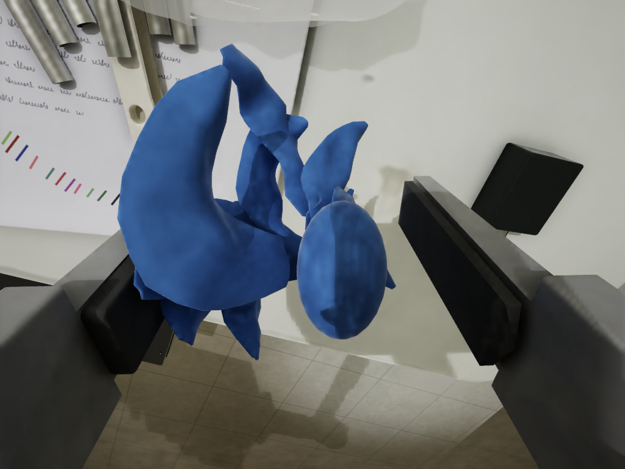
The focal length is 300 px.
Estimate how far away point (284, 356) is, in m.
1.49
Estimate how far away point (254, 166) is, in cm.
6.5
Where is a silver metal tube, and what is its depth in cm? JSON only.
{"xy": [77, 11], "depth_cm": 14.4}
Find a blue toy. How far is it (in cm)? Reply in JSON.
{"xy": [189, 226], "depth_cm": 4.1}
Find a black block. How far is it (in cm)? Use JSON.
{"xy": [526, 191], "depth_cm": 19.2}
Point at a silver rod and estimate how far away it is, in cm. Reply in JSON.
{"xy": [111, 29], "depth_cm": 13.3}
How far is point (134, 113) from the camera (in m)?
0.16
